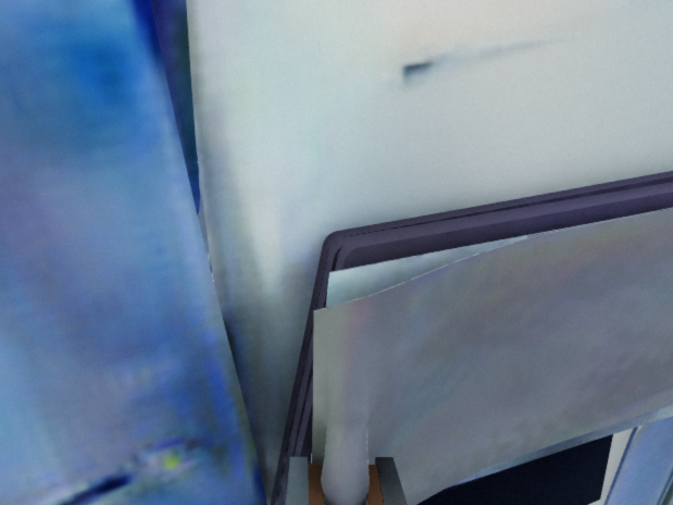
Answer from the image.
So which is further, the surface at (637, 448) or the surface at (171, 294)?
surface at (637, 448)

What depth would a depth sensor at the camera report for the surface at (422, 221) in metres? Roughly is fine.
0.15

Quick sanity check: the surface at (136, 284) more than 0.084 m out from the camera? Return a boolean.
True

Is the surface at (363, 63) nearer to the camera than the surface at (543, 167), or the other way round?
surface at (363, 63)

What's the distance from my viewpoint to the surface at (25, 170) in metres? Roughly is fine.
0.10

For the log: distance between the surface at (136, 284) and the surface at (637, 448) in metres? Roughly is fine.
0.23

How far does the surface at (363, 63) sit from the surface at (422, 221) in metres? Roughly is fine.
0.04

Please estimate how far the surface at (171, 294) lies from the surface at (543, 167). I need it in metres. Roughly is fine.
0.10

